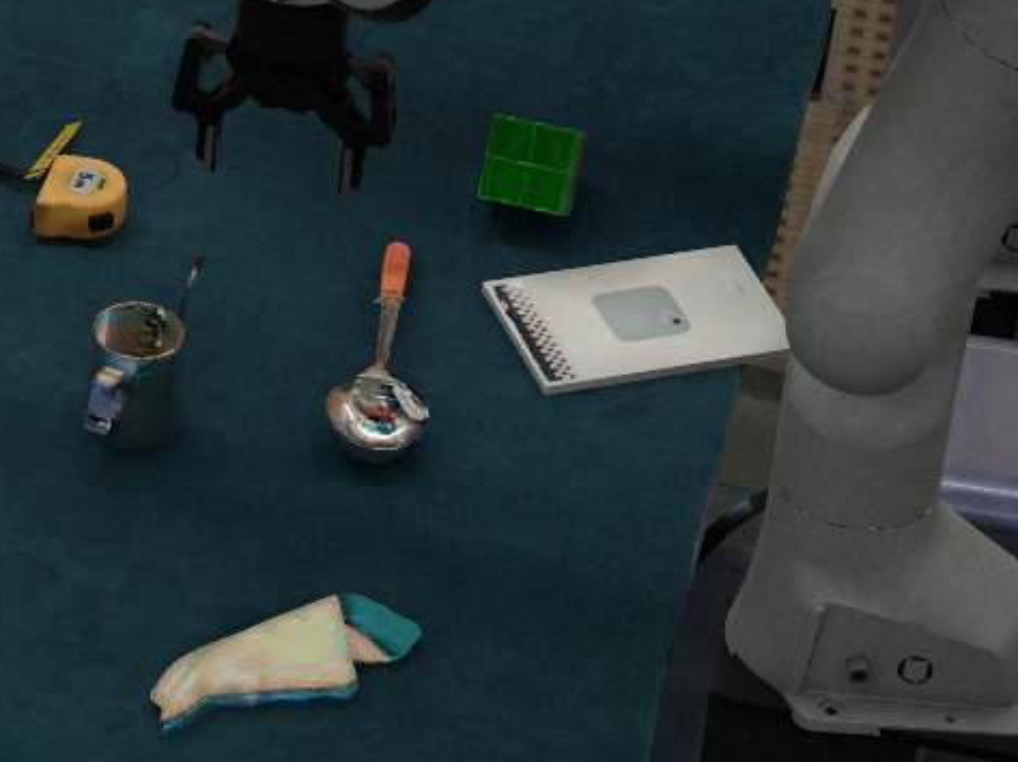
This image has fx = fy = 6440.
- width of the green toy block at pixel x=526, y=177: 0.06 m
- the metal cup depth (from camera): 4.44 m
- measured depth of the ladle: 4.43 m
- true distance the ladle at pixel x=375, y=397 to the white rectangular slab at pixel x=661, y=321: 0.24 m
